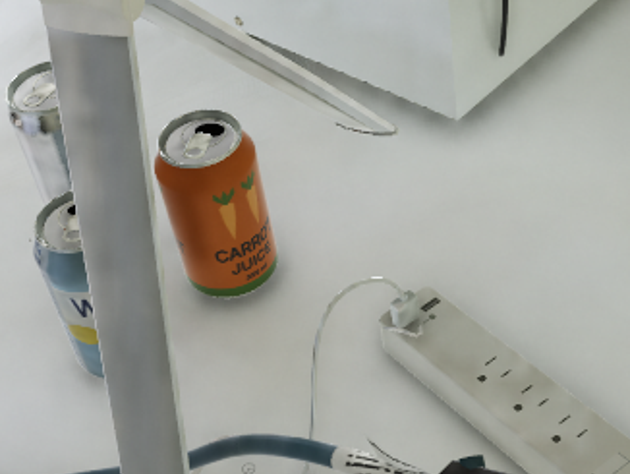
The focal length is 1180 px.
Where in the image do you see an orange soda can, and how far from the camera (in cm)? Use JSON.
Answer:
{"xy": [229, 190], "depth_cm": 72.9}

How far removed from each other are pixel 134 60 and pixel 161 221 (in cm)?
47.3

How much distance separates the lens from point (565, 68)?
0.929 meters

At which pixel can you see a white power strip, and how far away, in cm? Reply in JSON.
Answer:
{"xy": [431, 337], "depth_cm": 71.7}

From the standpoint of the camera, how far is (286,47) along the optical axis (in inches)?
38.23

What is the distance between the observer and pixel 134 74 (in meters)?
0.401

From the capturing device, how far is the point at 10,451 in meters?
0.731

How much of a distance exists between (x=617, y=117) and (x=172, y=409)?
1.671ft

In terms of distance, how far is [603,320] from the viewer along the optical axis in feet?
2.455

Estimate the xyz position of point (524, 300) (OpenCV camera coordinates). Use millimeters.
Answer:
(132, 41, 767)

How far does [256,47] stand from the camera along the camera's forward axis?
489mm

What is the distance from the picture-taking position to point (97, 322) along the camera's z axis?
0.473m

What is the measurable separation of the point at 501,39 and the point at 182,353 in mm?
320

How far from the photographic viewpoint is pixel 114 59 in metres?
0.399

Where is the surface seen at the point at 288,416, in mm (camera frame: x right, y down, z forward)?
(-16, 110, 724)
